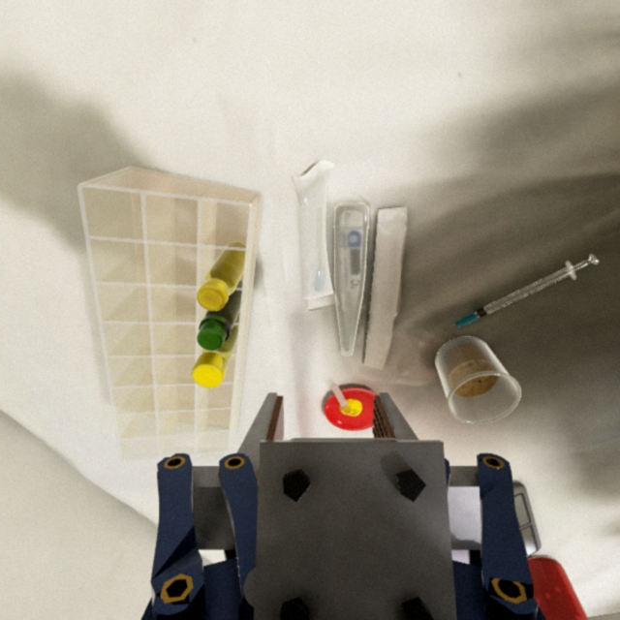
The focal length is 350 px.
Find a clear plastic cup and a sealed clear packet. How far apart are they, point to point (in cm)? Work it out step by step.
Clear plastic cup: at (457, 354), depth ≈ 29.9 cm
Sealed clear packet: at (311, 277), depth ≈ 27.8 cm
Gap across the image ≈ 13.9 cm
Depth gap = 29.9 − 27.8 = 2.1 cm
Distance = √(gap across the image² + depth gap²) = √(13.9² + 2.1²) = 14.1 cm
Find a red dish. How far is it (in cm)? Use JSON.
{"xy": [335, 412], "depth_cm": 36.8}
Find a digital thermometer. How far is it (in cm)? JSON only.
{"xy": [351, 266], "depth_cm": 27.1}
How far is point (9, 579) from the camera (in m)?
0.334
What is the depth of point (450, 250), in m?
0.275
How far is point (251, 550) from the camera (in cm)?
7.7
